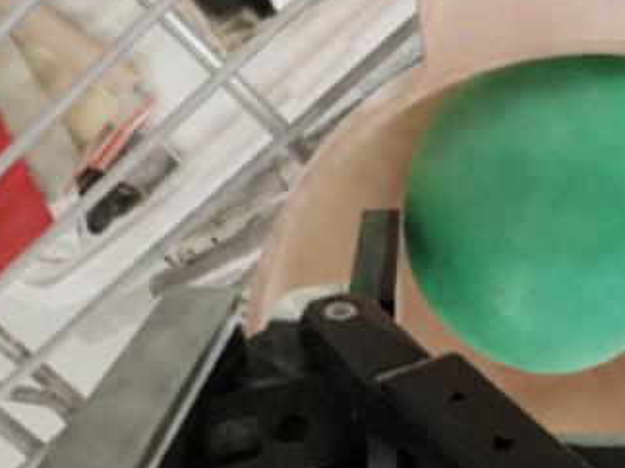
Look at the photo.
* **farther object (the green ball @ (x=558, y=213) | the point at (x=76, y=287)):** point at (x=76, y=287)
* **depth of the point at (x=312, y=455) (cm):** 12.2
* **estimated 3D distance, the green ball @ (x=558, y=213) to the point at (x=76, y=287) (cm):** 61.5
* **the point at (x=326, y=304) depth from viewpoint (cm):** 12.2
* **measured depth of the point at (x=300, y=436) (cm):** 12.1
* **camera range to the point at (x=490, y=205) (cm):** 13.5
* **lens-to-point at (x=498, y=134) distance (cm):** 13.5
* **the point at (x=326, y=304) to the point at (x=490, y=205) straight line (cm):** 3.3
